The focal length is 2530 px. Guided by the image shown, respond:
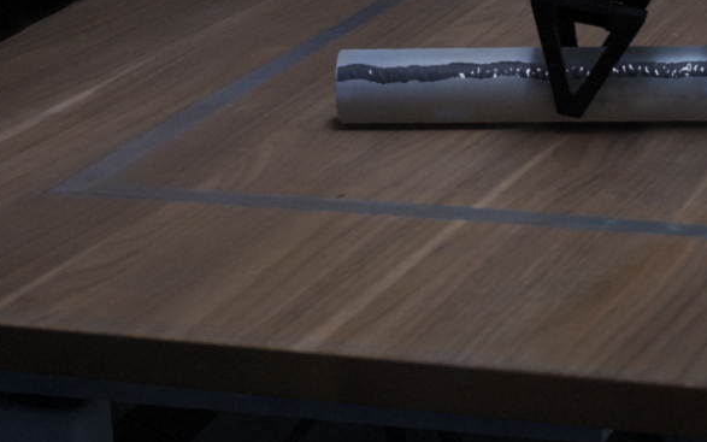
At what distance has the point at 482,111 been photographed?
4.995ft

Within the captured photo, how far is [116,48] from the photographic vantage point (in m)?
1.798

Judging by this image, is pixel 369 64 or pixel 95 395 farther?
pixel 369 64

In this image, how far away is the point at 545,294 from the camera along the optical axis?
1218mm

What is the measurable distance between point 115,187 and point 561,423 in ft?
1.352

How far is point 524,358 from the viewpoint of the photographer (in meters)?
1.133

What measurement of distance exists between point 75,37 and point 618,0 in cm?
46.9

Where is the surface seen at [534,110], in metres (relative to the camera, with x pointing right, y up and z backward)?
(0.108, 0.067, -1.517)

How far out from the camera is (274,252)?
130.8cm

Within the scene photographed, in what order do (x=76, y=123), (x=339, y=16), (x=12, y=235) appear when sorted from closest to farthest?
(x=12, y=235) → (x=76, y=123) → (x=339, y=16)

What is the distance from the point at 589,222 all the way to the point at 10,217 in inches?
12.61

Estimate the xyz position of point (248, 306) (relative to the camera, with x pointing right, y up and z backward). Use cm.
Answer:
(-5.1, -4.1, -122.5)

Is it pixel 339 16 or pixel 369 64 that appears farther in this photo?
pixel 339 16

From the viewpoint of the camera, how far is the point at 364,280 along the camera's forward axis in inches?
49.42

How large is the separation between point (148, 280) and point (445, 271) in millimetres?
149

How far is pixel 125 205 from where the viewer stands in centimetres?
140.8

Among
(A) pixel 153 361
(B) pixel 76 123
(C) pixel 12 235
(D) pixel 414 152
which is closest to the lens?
(A) pixel 153 361

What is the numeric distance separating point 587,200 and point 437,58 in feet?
0.640

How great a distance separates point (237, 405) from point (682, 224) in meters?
0.260

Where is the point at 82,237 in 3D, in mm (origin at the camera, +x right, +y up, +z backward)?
(-144, -9, -1351)

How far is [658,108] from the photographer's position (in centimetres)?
150.3

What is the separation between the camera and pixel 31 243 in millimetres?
1345
